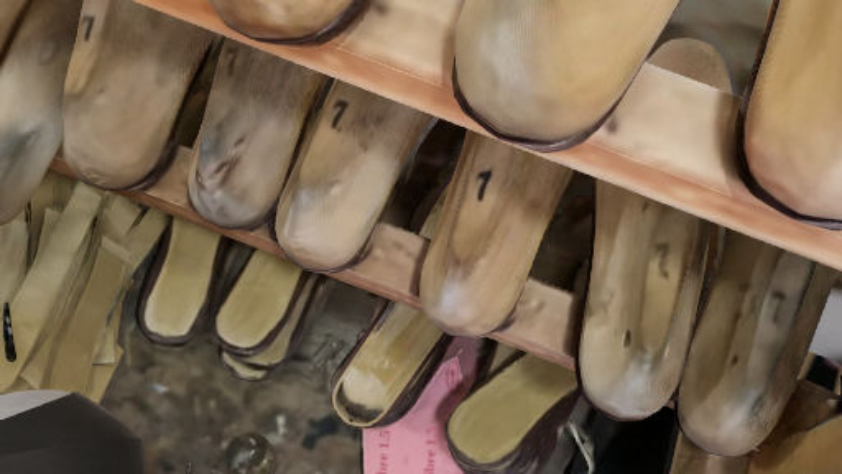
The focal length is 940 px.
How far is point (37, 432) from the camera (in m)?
0.34
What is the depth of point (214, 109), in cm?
49.3
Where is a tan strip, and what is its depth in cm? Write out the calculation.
Location: (83, 354)
Endpoints: (69, 316), (106, 330)
Size in pixels = sqrt((106 - 69)**2 + (330 - 316)**2) = 40 px
True size ~ 3.2 cm
Distance from the camera = focal length * true size / size in pixels = 940 * 3.2 / 40 = 75.2 cm
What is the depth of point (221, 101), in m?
0.49
